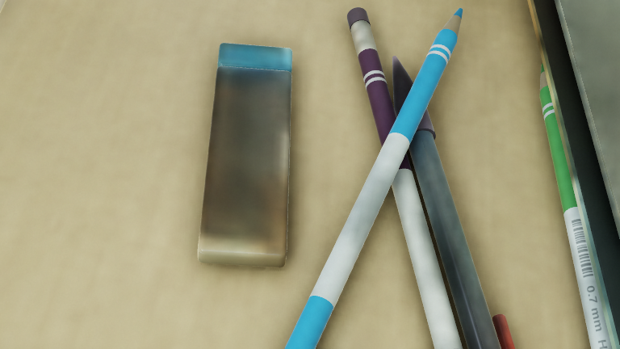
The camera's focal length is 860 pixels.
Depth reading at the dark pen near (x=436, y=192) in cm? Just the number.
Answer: 24.4
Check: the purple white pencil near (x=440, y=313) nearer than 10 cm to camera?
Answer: Nope.
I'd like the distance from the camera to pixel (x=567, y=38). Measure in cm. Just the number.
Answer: 27.8
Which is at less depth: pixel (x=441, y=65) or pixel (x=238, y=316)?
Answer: pixel (x=238, y=316)
